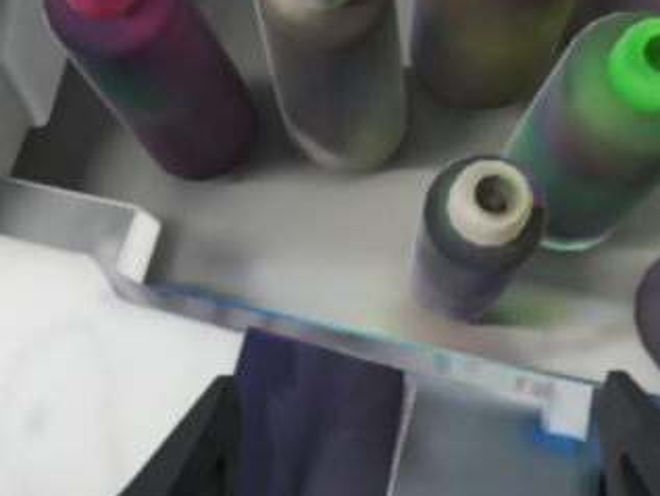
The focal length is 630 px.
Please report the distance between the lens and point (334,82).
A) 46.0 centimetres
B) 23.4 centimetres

B

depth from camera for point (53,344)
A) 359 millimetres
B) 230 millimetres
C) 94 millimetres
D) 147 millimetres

B

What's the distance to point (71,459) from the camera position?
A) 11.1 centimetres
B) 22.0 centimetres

B

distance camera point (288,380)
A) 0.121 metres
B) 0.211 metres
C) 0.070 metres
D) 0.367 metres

B

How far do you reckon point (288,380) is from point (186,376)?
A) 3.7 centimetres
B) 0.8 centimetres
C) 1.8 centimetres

A

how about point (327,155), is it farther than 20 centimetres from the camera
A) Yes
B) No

A

